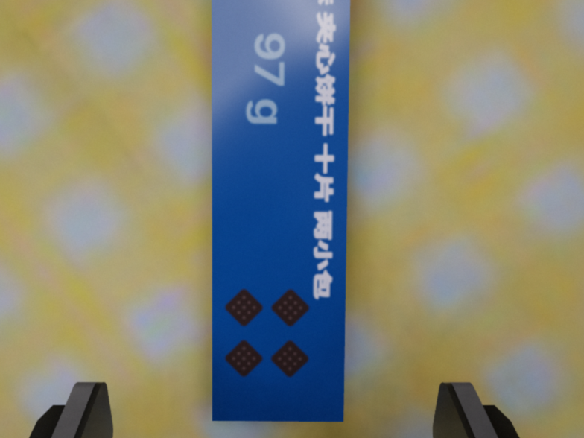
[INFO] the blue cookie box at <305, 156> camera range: 0.18 m
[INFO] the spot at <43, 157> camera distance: 0.23 m
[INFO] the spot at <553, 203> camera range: 0.24 m
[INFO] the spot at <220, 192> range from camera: 0.19 m
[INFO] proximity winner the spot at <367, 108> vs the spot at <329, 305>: the spot at <329, 305>
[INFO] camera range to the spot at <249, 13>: 0.18 m
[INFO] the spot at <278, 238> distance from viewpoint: 0.19 m
